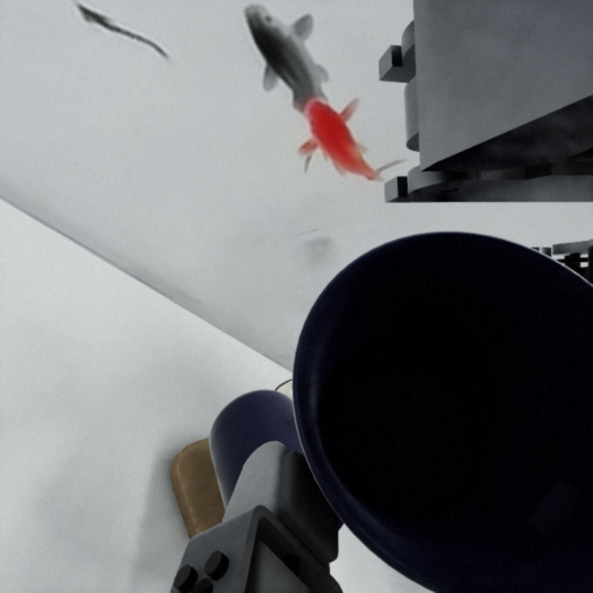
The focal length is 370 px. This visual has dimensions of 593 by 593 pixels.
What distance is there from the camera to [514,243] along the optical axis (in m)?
0.095

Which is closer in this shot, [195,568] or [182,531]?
[195,568]

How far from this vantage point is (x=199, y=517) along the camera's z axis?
0.950ft

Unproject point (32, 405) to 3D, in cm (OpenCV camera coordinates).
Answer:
(-18.8, 7.8, 26.1)

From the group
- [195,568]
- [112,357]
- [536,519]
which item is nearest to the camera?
[195,568]

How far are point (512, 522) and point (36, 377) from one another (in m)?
0.308

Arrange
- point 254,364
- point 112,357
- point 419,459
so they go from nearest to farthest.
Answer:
point 419,459 → point 112,357 → point 254,364

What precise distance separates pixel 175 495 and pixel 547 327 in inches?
11.80

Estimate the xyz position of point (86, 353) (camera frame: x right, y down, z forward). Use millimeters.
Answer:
(-182, 49, 317)

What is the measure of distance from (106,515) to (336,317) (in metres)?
0.254

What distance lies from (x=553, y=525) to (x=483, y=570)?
2.4cm

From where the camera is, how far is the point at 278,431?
0.249 m

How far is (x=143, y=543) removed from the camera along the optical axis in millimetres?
262

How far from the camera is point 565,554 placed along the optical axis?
0.074m

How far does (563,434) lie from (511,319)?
3.5cm

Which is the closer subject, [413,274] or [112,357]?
[413,274]

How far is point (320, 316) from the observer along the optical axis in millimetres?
91

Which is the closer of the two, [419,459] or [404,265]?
[404,265]

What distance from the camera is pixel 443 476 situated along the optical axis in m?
0.152

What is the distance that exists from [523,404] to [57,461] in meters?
0.284

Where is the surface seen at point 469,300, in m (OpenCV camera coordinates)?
(0.057, 0.001, 0.120)

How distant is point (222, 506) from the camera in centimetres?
31.1

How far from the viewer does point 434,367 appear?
16.9 cm
